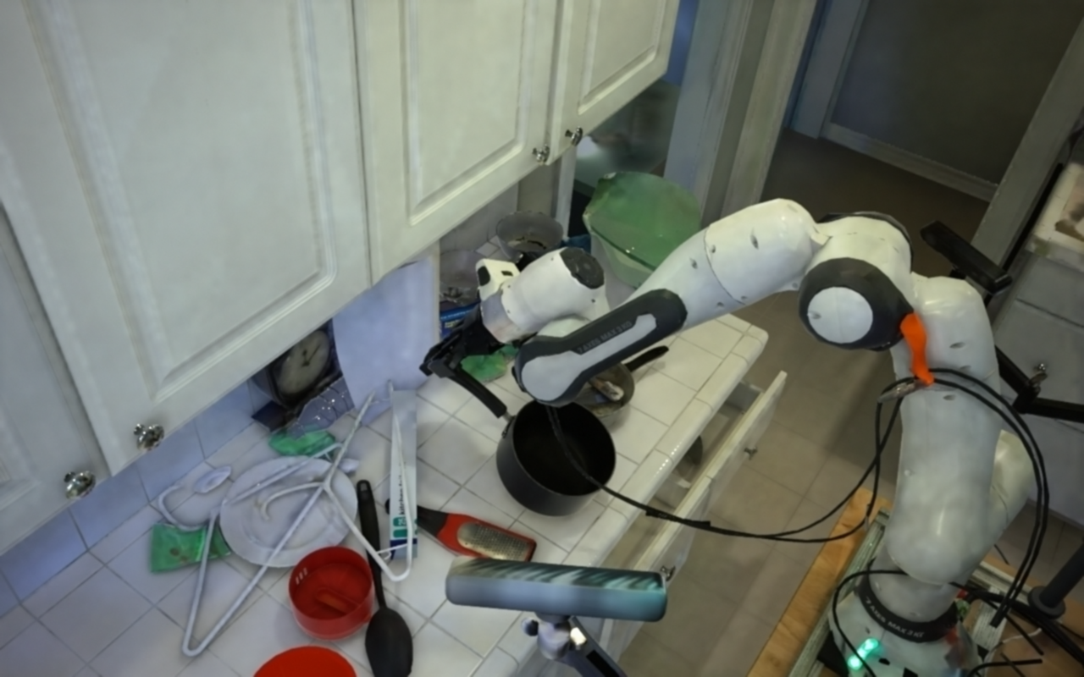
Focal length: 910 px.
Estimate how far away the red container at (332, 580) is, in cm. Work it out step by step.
Actual span ≈ 13.3 cm
Edges: (324, 547), (339, 639)
Span in pixels = √((339 - 324)² + (639 - 547)²) = 93 px
Distance = focal length · actual span / span in pixels = 910 · 13.3 / 93 = 130.1 cm
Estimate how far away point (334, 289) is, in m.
1.086
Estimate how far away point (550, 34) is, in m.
1.234
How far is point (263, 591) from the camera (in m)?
1.368
